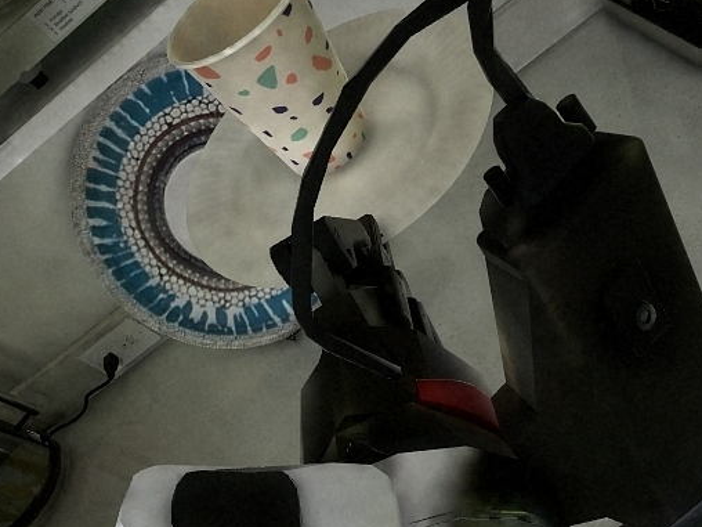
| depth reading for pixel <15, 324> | 1012 millimeters |
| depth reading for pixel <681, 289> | 150 millimeters |
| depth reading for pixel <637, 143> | 129 millimeters |
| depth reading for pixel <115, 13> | 503 millimeters |
